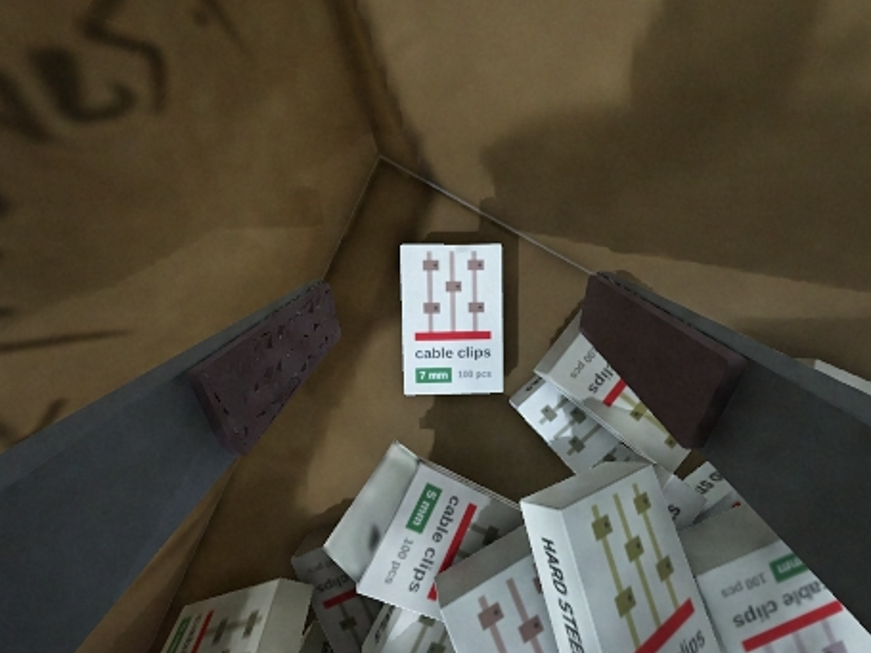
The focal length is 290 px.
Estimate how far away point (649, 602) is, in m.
0.113
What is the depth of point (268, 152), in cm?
10.8
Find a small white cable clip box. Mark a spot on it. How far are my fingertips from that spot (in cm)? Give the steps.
Where the fingertips would meet: pixel (459, 304), depth ≈ 9.7 cm
Small white cable clip box: pixel (446, 322), depth ≈ 17.8 cm
Forward = object depth − fingertip depth = 17.8 − 9.7 = 8.1 cm
Right of the fingertips ≈ -0.6 cm
Down from the fingertips ≈ -0.4 cm
Straight-line distance = √(forward² + right² + down²) = √(8.1² + (-0.6)² + (-0.4)²) = 8.1 cm
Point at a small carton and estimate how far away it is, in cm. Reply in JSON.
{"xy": [605, 556], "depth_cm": 11.1}
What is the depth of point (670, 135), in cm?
8.9
